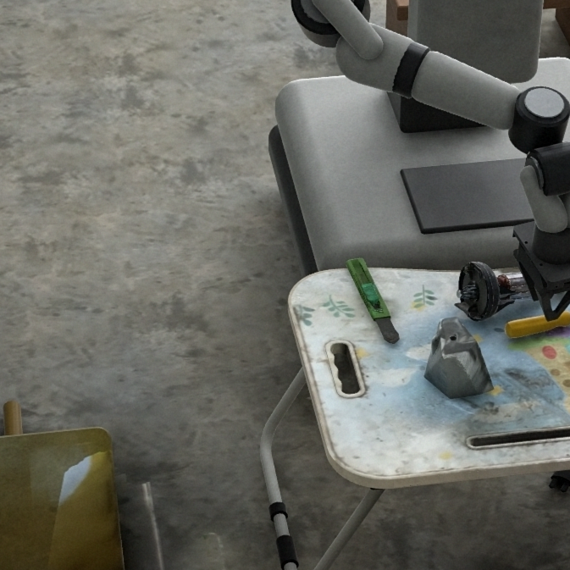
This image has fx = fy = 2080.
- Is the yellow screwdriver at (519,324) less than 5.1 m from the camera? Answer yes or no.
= yes
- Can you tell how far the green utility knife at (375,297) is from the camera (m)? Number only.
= 2.59
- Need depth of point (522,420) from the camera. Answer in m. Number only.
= 2.42
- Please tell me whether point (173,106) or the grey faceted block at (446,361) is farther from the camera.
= point (173,106)
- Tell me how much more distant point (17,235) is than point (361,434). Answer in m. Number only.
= 0.73
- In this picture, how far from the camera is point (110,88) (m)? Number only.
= 3.45
